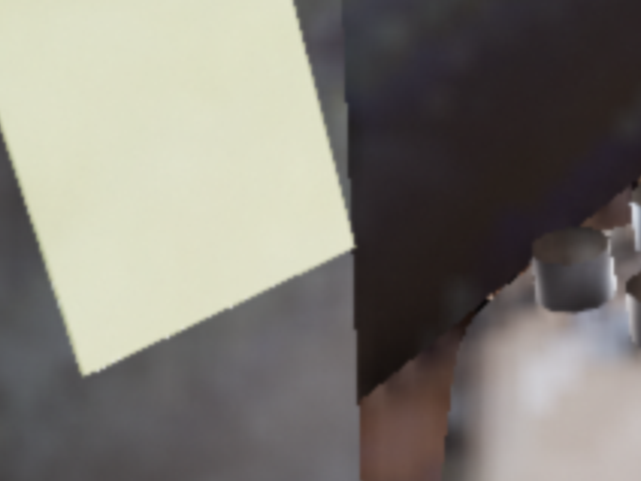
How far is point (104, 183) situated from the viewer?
0.464m

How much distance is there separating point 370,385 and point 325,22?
9.3 cm

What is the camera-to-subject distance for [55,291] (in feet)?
1.513

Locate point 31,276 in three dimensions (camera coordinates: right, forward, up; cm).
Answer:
(-2.5, 45.8, -0.3)

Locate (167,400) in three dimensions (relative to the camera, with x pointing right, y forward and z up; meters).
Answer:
(-0.014, 0.482, -0.015)

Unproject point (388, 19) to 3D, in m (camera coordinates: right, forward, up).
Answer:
(0.007, 0.563, 0.024)

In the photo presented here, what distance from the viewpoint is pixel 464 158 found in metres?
0.584

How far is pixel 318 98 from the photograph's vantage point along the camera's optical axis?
494mm

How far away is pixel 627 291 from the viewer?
0.522 metres

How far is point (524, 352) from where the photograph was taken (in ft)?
1.723

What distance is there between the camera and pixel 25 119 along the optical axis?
451 mm

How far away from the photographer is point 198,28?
47.2cm

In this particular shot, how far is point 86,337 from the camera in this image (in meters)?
0.467

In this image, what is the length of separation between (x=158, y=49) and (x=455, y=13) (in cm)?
11.2
